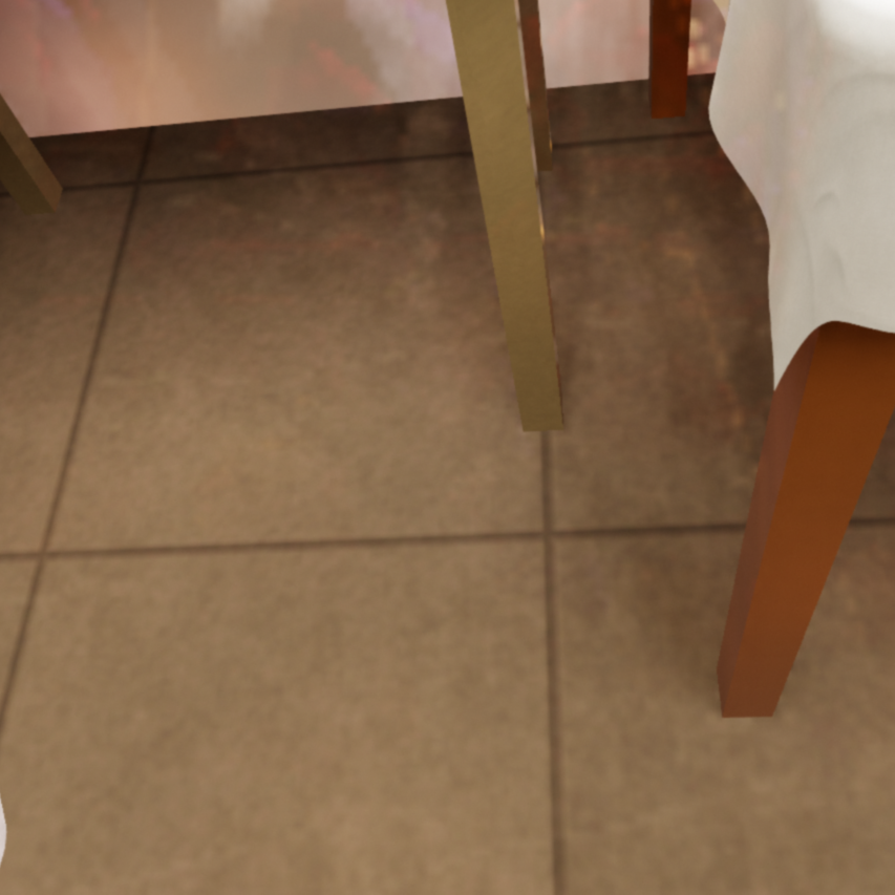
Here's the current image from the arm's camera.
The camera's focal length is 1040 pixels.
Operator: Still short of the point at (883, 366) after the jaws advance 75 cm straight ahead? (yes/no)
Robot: no
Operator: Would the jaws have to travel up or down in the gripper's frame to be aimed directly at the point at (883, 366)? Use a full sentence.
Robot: In the tool frame, pointing straight at the point at (883, 366) requires the gripper to move down.
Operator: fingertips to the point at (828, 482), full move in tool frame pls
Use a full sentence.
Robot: The fingertips will meet the point at (828, 482) after a gripper-frame move of 17.7 cm right, 16.7 cm down and 36.5 cm forward.
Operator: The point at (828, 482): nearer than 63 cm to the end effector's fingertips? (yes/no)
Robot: yes
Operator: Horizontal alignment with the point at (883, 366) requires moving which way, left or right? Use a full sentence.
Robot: To line up with the point at (883, 366), the gripper must shift right.
